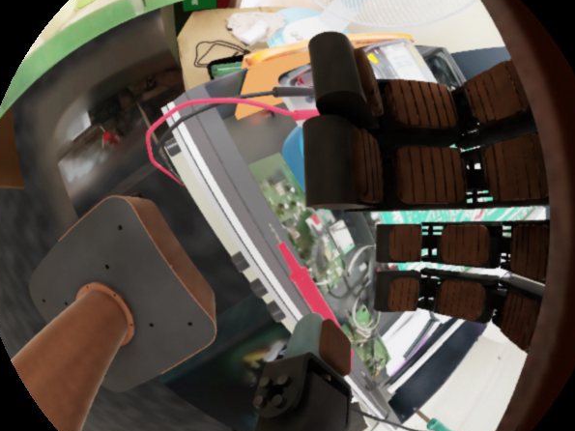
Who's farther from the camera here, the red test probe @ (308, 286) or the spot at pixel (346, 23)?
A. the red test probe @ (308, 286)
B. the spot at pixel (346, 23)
B. the spot at pixel (346, 23)

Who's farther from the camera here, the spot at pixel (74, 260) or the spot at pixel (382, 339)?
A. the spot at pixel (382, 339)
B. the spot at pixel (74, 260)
B. the spot at pixel (74, 260)

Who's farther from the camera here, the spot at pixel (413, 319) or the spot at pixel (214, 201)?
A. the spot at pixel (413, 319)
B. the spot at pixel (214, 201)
A. the spot at pixel (413, 319)

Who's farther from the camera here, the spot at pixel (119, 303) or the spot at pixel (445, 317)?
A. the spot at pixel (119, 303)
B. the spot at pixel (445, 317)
A. the spot at pixel (119, 303)

